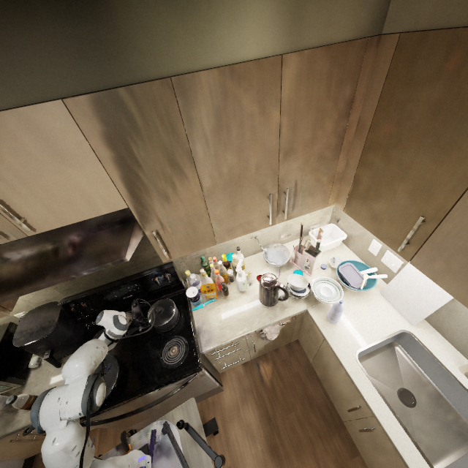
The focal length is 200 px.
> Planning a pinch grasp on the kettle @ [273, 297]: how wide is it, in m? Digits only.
0.183
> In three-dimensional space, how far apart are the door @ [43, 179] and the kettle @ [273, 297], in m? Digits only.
1.294
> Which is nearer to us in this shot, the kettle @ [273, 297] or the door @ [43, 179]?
door
